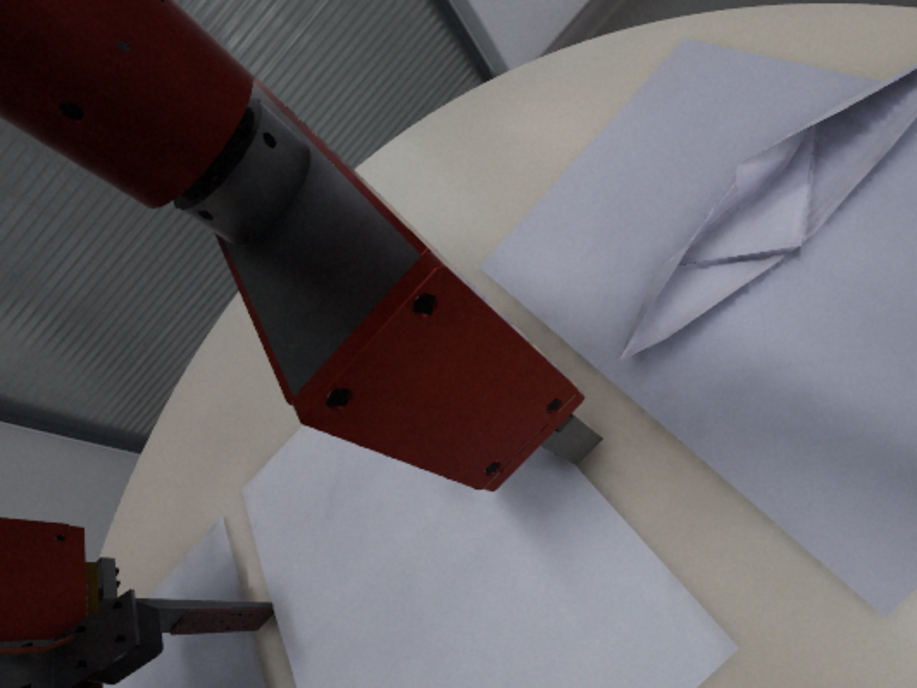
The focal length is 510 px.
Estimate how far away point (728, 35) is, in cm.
32.6
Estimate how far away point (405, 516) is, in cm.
30.3
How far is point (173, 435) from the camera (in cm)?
49.1
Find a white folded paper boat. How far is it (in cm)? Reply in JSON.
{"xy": [776, 195], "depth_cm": 25.5}
